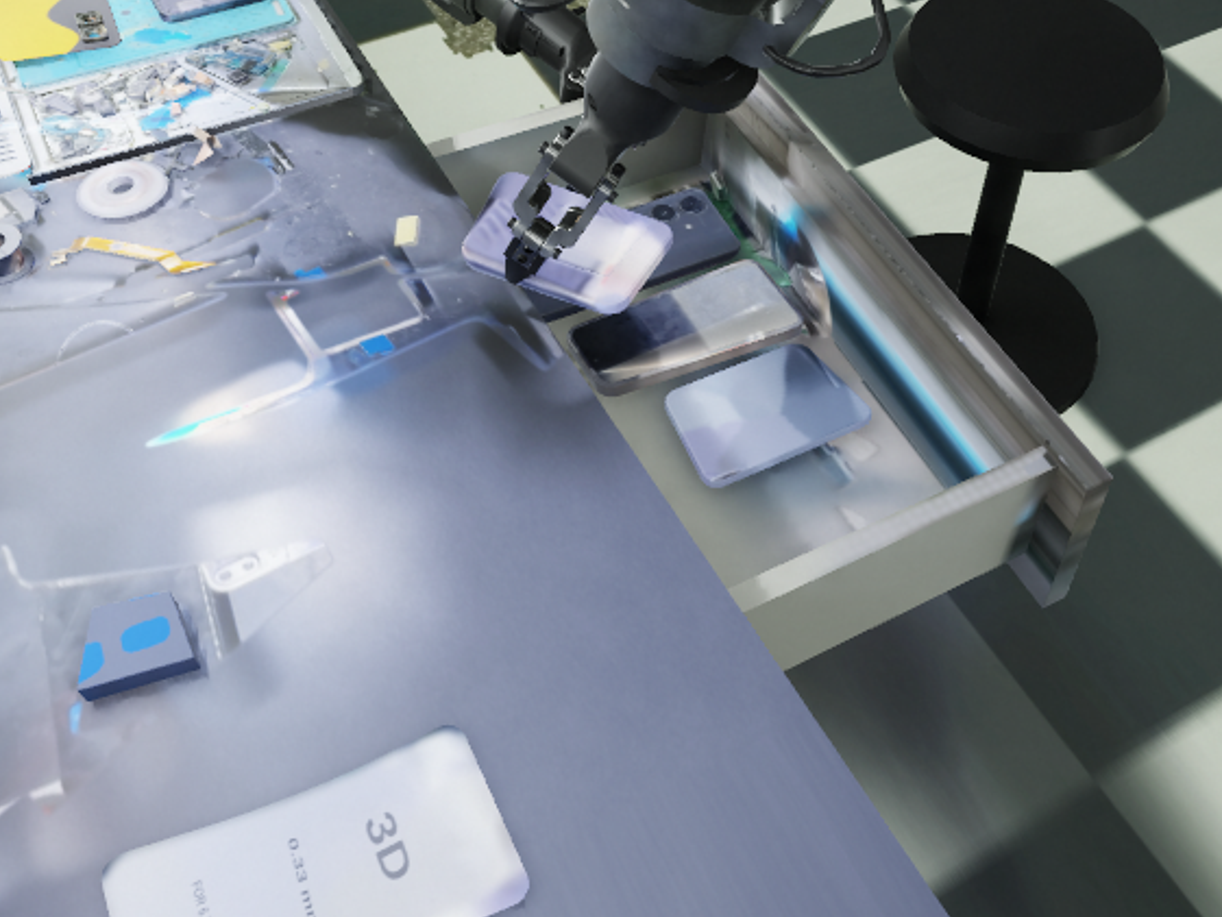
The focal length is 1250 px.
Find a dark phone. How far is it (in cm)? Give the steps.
Location: (671, 316)
Endpoints: (577, 362), (784, 293)
Size in the image = √((784 - 577)² + (362 - 293)²) = 218 px
True size ≈ 16.4 cm
Depth = focal length × true size / size in the image = 1250 × 16.4 / 218 = 94.0 cm
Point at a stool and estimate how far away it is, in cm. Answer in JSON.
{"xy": [1079, 105], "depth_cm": 148.1}
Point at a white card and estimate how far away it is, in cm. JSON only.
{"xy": [382, 857], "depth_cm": 54.7}
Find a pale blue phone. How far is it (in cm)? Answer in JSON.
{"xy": [748, 399], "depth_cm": 87.2}
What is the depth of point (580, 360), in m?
0.882
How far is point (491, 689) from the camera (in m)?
0.600
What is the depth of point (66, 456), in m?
0.665
